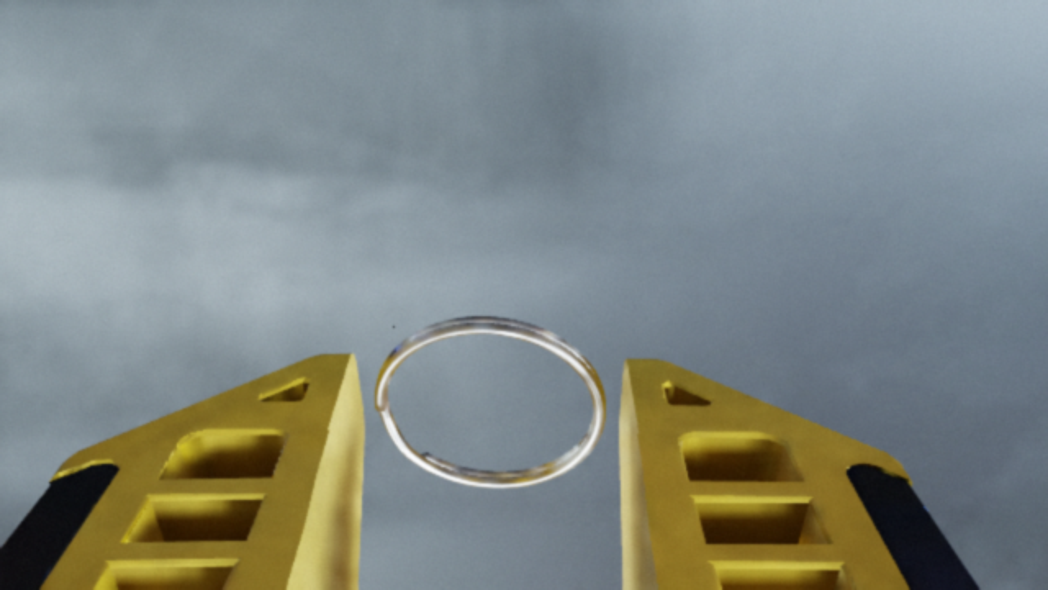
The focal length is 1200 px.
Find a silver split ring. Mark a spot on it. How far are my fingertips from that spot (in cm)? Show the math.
Where the fingertips would meet: at (490, 396), depth ≈ 14.8 cm
Silver split ring: at (424, 462), depth ≈ 15.1 cm
Ahead = object depth - fingertip depth = 15.1 - 14.8 = 0.3 cm
Right of the fingertips ≈ -0.8 cm
Down from the fingertips ≈ 0.9 cm
Distance = √(ahead² + right² + down²) = √(0.3² + (-0.8)² + 0.9²) = 1.2 cm
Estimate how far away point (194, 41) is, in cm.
14.6
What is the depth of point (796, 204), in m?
0.167
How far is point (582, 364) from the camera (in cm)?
13.9
